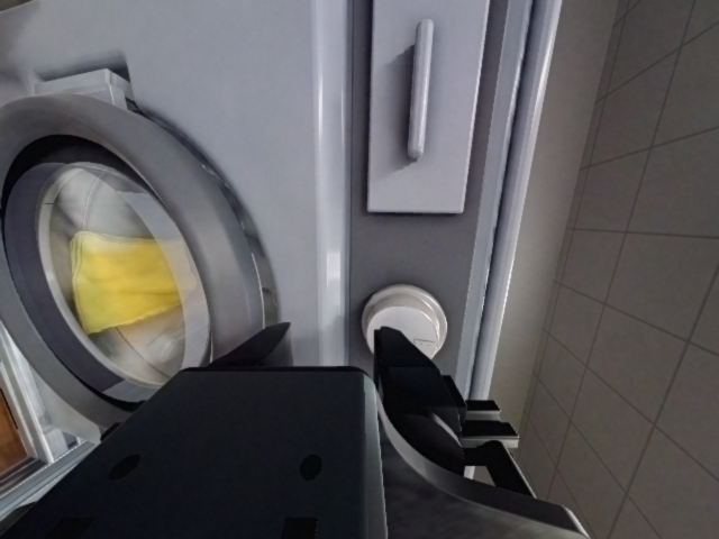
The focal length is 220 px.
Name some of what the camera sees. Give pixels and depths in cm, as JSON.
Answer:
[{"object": "washing machine soap drawer", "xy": [435, 162], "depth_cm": 10.8}]

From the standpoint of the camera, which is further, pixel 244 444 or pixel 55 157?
pixel 55 157

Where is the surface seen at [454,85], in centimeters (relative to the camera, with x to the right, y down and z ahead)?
(4.3, -8.3, 9.9)

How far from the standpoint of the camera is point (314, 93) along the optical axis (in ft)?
0.345

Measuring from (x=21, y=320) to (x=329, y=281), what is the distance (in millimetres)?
274

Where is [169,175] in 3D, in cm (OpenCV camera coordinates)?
(-9.7, -4.8, 11.2)

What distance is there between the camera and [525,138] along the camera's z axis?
0.101 meters

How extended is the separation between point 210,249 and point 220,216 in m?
0.020

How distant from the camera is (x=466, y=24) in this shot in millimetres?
94

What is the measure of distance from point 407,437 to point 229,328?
116mm

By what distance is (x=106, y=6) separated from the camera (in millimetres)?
122

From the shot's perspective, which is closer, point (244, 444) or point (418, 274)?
point (244, 444)

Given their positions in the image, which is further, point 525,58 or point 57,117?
point 57,117

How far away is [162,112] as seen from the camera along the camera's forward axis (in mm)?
128

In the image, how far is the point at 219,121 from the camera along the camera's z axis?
0.395ft

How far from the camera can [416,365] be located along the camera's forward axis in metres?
0.062

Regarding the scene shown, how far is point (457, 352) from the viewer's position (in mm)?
131
